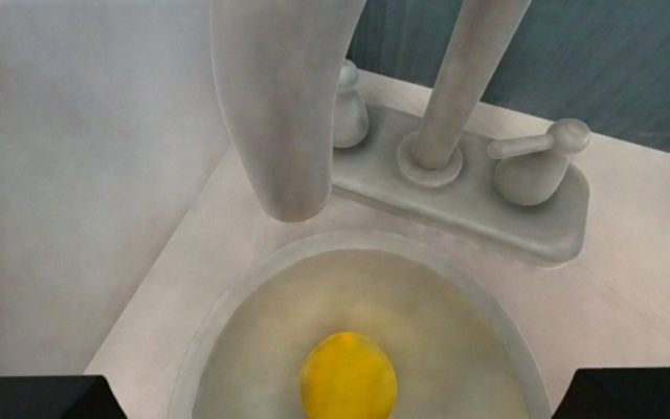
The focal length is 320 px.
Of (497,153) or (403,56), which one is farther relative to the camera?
(403,56)

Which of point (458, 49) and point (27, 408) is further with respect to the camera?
point (458, 49)

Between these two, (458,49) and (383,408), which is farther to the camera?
(383,408)

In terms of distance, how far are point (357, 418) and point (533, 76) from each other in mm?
198

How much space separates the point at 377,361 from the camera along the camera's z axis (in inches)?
5.98

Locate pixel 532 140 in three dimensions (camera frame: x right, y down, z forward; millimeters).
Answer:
(79, -27, 126)

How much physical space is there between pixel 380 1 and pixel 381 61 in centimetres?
3.8

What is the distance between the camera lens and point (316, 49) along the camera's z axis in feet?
0.12

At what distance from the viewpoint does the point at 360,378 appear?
149mm

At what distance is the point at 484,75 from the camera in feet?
0.35

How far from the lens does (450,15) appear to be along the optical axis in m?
0.17

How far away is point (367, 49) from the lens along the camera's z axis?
0.677ft

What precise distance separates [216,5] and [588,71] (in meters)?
0.20

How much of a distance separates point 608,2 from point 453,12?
6.4 cm

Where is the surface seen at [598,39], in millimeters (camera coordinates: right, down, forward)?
(124, -80, 149)

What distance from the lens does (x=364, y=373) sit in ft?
0.49

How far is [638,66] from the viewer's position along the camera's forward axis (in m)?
0.15
